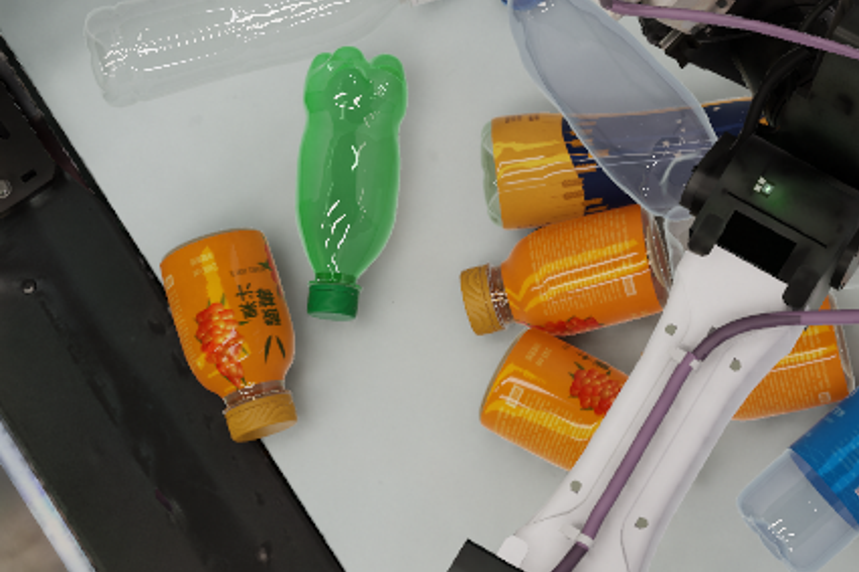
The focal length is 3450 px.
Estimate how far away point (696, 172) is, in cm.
164.0
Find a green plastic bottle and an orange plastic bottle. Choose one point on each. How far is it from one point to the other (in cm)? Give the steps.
Green plastic bottle: pixel (356, 188), depth: about 201.5 cm
Orange plastic bottle: pixel (229, 263), depth: about 200.3 cm
Offset in the image plane: about 8.5 cm
Depth offset = 201.5 - 200.3 = 1.2 cm
Distance = sqrt(offset in the image plane^2 + depth offset^2) = sqrt(8.5^2 + 1.2^2) = 8.6 cm
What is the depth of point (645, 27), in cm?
174.8
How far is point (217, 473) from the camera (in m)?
2.036
